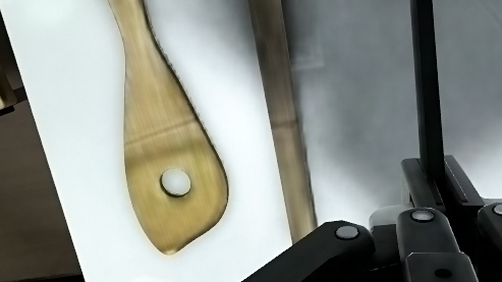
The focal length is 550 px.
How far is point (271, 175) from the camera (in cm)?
33.8
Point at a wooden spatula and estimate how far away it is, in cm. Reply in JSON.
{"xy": [162, 107], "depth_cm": 31.9}
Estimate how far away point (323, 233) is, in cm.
12.1
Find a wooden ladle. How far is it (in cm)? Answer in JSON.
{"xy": [290, 150], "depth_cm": 31.4}
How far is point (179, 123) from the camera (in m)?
0.322
